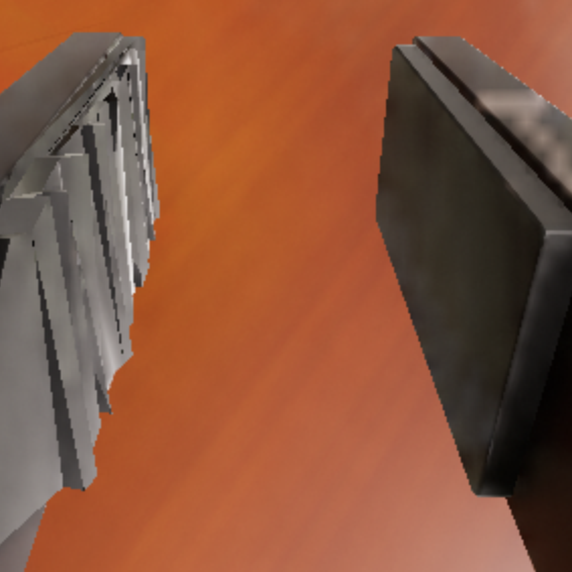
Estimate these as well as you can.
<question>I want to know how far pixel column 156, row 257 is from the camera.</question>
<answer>132 mm</answer>
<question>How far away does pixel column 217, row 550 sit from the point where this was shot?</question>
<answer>135 mm</answer>
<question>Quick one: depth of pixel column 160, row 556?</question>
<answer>132 mm</answer>
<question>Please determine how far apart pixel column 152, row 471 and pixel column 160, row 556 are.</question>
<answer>16 mm</answer>
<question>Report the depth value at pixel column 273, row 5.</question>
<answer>140 mm</answer>
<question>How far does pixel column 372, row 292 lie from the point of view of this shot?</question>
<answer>146 mm</answer>
